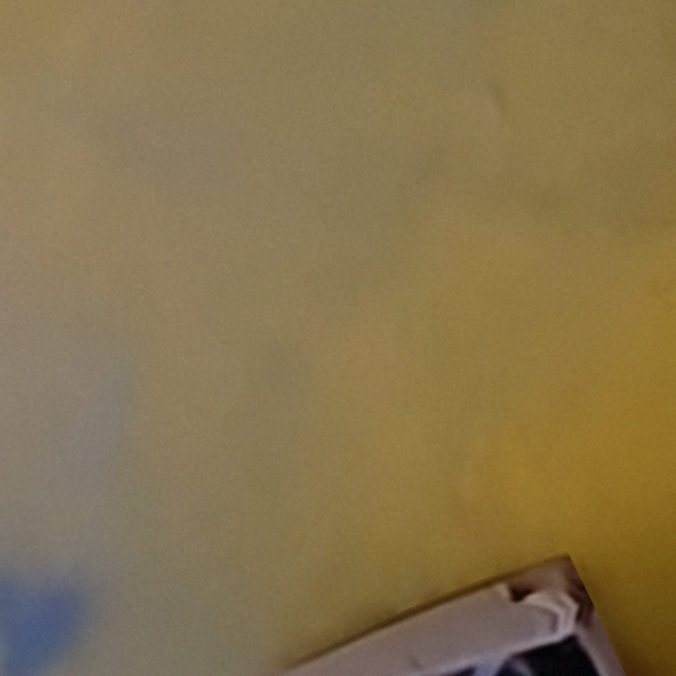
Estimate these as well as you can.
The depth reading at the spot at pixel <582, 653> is 1.23 meters.
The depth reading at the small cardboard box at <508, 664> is 1.23 meters.
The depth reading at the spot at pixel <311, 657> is 1.34 meters.
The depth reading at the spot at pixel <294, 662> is 1.34 meters.
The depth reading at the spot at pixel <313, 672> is 1.30 meters.
